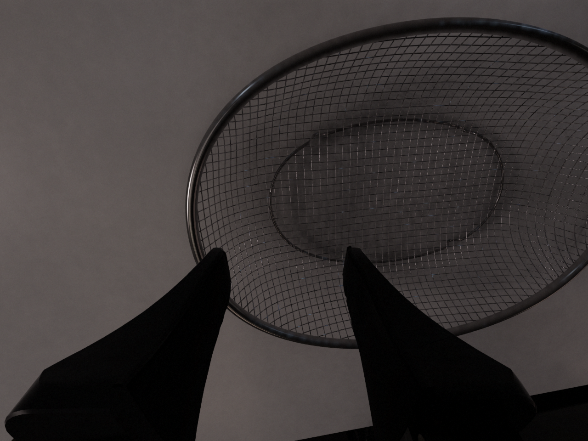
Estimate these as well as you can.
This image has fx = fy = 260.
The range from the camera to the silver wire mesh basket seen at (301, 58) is 13.1 cm.
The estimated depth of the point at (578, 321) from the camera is 31.6 cm.
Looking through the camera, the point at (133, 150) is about 19.9 cm away.
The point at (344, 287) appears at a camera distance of 11.9 cm.
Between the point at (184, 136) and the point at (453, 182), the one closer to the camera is the point at (184, 136).
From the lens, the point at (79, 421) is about 4.8 cm away.
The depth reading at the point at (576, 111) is 23.1 cm.
